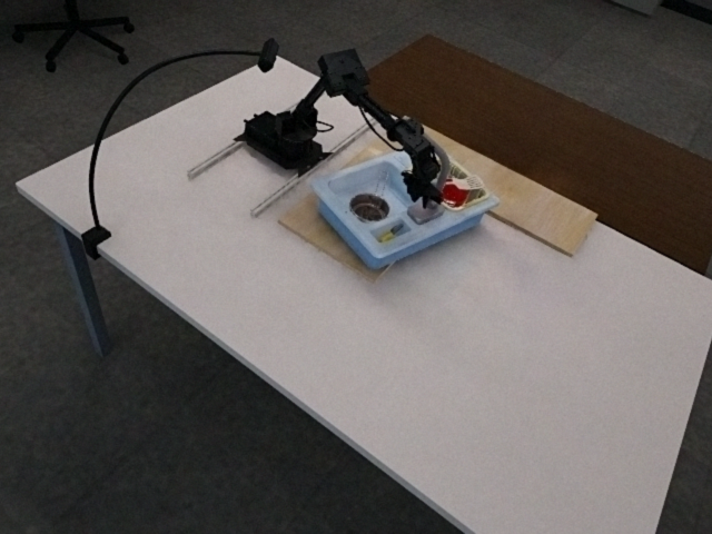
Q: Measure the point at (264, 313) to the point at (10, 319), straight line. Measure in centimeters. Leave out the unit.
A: 122
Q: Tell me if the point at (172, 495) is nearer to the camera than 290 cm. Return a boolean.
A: true
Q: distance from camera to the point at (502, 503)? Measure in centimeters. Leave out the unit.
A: 97
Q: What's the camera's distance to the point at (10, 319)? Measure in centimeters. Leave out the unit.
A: 186
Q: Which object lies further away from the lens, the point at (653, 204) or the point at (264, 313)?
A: point at (653, 204)
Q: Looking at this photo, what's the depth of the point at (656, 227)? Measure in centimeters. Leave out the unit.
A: 160
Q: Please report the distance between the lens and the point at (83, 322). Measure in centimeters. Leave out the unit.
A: 190
